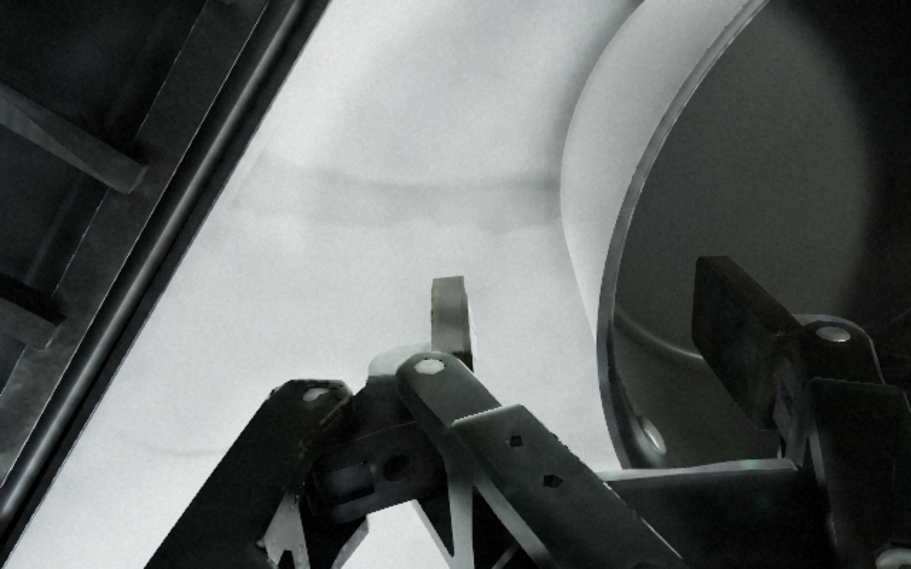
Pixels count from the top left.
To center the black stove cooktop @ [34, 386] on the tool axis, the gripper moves 160mm to the left and 53mm down.
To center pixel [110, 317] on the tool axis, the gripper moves 138mm to the left and 36mm down.
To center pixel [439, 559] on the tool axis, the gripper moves 31mm to the left and 149mm down.
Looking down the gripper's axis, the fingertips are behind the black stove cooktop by 58mm.
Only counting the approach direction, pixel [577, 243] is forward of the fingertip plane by 24mm.
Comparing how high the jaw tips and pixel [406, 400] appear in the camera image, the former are higher.
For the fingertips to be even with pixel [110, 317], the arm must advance 72mm.
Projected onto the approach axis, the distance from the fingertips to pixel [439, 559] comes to 75mm.
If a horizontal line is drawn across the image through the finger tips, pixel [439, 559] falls below it.
